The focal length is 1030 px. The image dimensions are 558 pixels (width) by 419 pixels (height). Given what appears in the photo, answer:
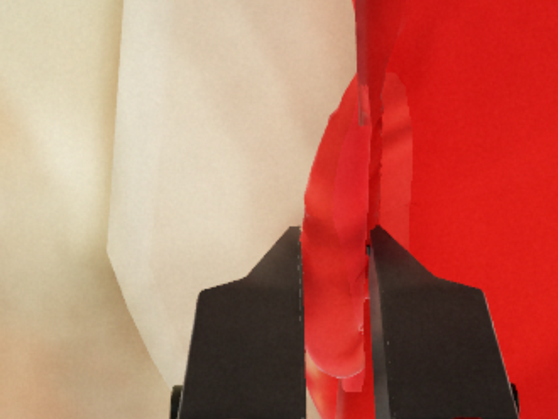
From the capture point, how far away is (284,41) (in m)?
0.169

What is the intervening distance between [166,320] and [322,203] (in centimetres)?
6.8

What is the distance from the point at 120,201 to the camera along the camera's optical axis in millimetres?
184

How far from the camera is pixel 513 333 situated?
18.3 centimetres

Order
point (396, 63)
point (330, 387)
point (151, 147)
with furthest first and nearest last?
1. point (330, 387)
2. point (151, 147)
3. point (396, 63)

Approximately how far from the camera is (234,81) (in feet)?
0.562

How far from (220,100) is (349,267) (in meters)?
0.044

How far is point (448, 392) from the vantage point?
0.105 meters

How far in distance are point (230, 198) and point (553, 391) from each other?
0.071m

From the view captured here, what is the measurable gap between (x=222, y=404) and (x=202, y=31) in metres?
0.078

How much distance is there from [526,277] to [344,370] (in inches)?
1.60

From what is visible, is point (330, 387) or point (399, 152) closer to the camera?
point (399, 152)

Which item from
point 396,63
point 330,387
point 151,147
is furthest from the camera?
point 330,387

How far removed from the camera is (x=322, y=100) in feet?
0.579

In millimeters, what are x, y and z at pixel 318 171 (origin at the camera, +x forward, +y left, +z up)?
(141, -5, 5)

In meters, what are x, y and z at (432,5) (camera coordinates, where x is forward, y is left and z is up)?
(0.137, -0.021, 0.027)

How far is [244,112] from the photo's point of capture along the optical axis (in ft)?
0.574

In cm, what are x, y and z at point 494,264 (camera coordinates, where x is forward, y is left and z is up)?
(17.4, -3.6, -0.9)

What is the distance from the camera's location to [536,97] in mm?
157

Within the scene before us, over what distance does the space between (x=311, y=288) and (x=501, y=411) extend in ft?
0.156

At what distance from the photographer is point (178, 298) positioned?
19.5 centimetres

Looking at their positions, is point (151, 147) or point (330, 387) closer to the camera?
point (151, 147)
